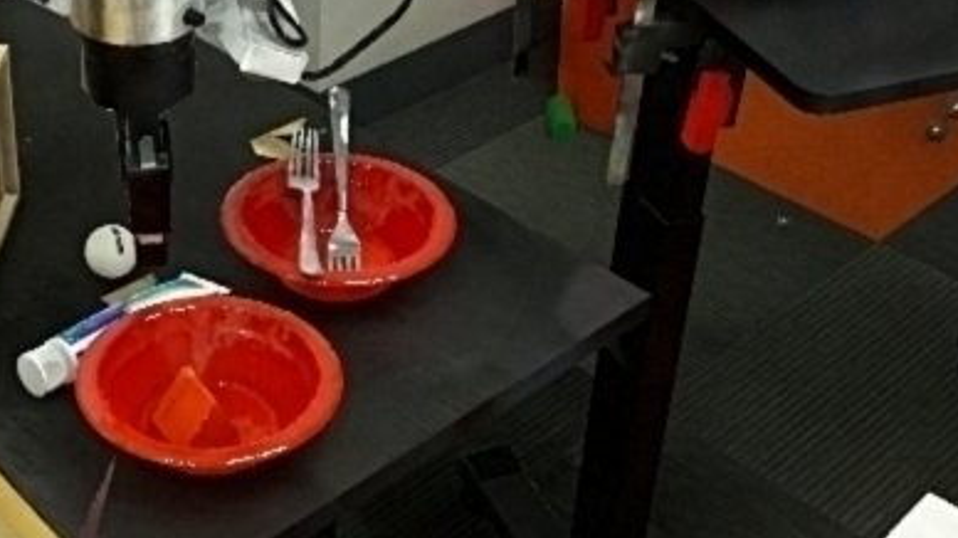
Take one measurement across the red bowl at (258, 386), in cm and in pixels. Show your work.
Real size ~ 17.6 cm
Edges: (74, 386), (342, 386)
Size in pixels = 342 - 74 = 268 px
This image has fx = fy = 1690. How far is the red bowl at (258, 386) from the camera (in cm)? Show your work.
Depth = focal length * real size / size in pixels = 1690 * 17.6 / 268 = 111.0 cm
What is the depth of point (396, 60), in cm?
290.0
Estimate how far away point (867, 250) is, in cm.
266.4
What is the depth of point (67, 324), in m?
1.244
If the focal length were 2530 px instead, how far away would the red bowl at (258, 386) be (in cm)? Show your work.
Depth = focal length * real size / size in pixels = 2530 * 17.6 / 268 = 166.1 cm
